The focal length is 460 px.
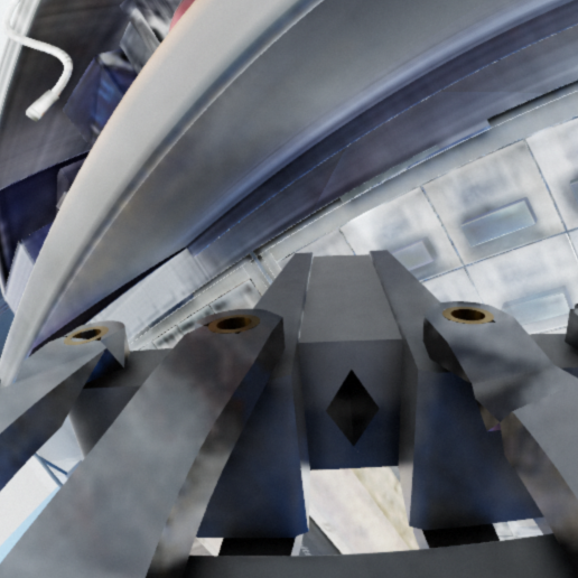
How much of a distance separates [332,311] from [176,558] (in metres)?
0.052

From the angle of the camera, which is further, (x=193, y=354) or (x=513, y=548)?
(x=193, y=354)

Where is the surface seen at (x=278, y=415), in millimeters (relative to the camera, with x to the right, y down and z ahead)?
(-1, 14, 49)

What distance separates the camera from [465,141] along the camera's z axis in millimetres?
215

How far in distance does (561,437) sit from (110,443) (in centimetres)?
3.2

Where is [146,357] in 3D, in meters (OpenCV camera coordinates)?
(-0.018, 0.008, 0.057)

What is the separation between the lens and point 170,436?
3.1 cm

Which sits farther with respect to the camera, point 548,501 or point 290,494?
point 290,494

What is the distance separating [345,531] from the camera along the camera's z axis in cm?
28.2

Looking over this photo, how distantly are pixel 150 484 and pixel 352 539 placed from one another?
1.009 feet

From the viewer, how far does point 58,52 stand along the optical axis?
11.28 inches

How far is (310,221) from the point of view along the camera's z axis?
296 mm

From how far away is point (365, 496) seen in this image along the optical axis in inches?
12.03

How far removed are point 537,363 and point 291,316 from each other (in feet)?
0.122

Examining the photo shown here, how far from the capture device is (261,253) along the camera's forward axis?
335 millimetres

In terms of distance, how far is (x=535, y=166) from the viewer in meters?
0.198

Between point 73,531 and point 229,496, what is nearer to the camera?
point 73,531
